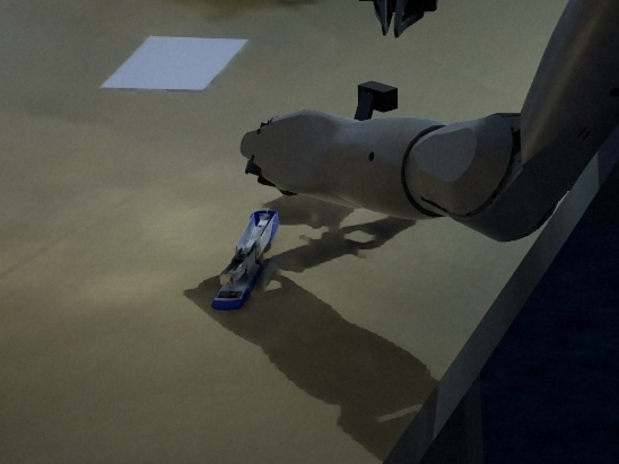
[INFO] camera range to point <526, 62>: 451 cm.
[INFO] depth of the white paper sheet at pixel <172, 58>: 462 cm.
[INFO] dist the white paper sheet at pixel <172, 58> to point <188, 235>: 67 cm.
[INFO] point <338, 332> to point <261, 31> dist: 110 cm.
